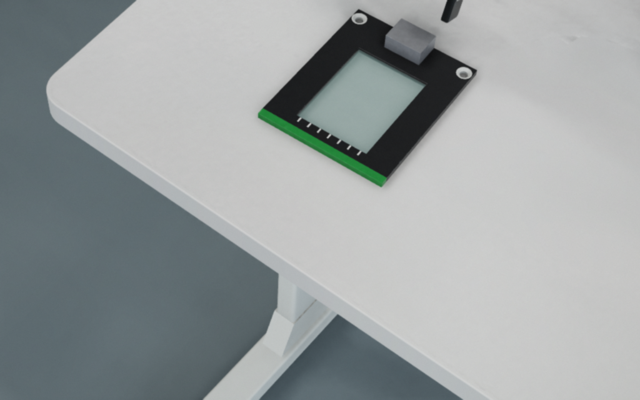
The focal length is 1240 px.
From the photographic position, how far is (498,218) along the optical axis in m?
0.99

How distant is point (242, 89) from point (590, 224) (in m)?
0.31

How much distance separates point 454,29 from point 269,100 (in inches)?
7.42

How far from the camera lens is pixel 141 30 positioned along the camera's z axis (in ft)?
3.59

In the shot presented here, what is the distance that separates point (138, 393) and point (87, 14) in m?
0.74

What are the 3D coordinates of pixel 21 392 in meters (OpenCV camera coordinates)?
(-0.412, 0.266, 1.704)

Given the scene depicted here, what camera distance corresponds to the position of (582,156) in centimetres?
103.2

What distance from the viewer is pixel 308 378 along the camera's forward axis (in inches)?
68.47

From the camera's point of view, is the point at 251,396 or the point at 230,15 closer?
the point at 230,15

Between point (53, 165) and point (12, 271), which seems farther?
point (53, 165)

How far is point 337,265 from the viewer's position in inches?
37.58

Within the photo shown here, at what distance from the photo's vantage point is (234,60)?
1.08m

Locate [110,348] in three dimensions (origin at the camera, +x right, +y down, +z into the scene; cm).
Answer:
(-29.7, 21.0, 175.2)

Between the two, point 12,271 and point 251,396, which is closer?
point 251,396

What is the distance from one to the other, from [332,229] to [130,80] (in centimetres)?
22.8

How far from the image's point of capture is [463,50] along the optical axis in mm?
1097

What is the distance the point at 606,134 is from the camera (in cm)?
104.8
